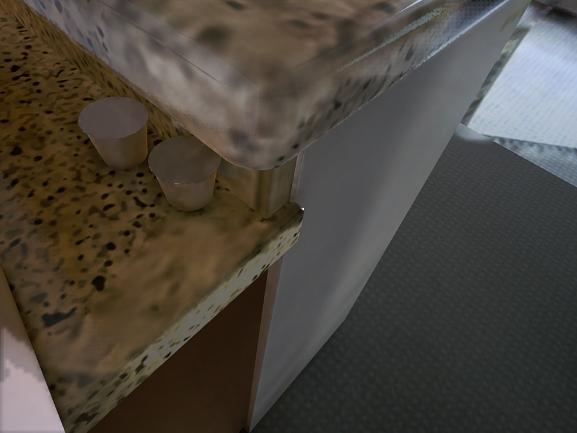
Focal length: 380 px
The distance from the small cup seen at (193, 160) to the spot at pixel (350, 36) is 4.2 inches.
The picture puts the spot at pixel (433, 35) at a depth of 5.6 inches.
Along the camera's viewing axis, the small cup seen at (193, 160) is 7.4 inches out.
